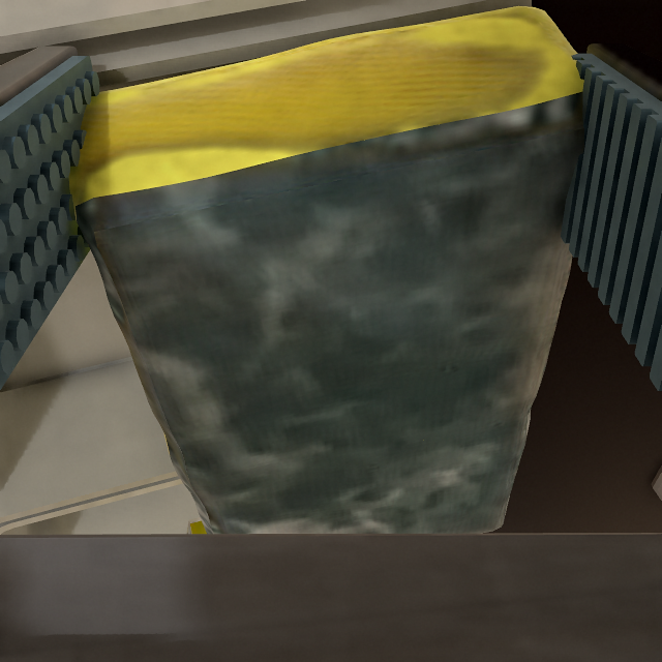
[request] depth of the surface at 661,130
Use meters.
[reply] Approx. 0.075 m
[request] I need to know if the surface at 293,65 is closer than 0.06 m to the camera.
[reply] No
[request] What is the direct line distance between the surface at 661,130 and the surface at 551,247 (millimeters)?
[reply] Approx. 36 mm
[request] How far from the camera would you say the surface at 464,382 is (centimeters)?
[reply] Approx. 13.3 cm
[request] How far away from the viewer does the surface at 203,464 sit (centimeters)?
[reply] Approx. 13.1 cm
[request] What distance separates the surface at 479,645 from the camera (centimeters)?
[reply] Approx. 2.3 cm
